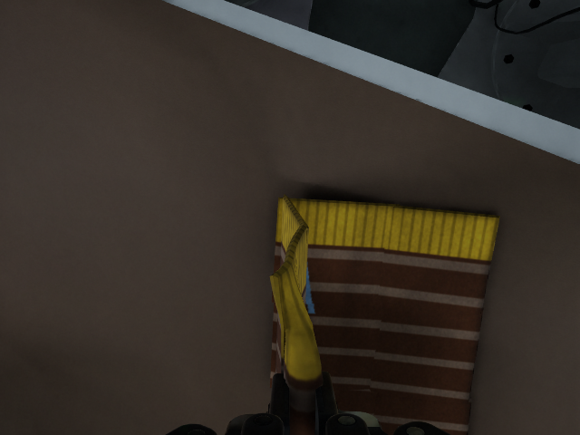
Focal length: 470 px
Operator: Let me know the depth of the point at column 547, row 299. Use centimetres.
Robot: approximately 33.9 centimetres
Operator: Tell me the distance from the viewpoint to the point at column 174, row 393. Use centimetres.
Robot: approximately 41.6 centimetres
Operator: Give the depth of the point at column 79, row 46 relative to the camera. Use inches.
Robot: approximately 13.7 inches
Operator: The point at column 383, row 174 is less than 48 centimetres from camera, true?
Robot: yes
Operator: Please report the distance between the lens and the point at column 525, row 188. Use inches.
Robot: approximately 12.7 inches
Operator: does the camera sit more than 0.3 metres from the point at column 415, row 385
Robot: yes
